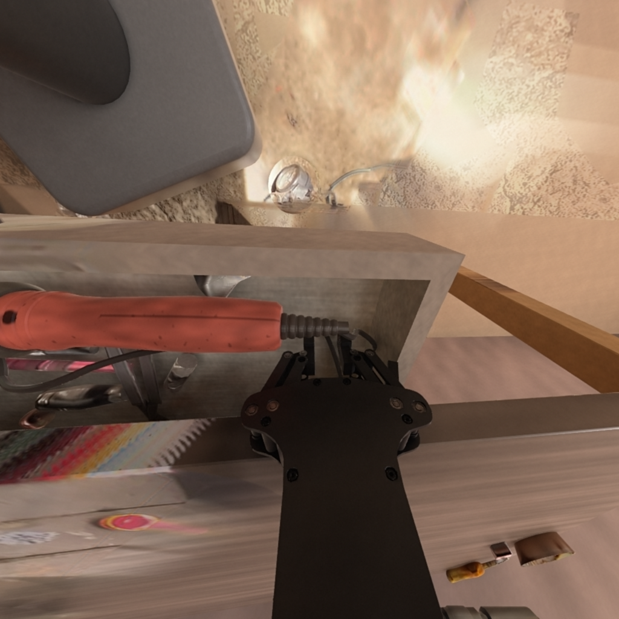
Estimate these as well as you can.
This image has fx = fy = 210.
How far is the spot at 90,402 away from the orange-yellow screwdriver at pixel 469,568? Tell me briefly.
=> Around 65.3 cm.
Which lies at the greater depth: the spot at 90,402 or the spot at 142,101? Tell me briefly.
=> The spot at 142,101 is further away.
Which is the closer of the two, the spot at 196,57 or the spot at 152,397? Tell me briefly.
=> Closer: the spot at 152,397
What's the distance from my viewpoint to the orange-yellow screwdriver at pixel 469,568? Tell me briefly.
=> Estimated at 37.8 cm.
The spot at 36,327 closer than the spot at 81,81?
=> Yes
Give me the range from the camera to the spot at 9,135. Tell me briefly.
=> Close to 39.5 cm.
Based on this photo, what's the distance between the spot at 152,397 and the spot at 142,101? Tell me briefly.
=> About 54.2 cm, straight-line.
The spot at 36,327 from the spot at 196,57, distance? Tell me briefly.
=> I'd say 53.6 cm.
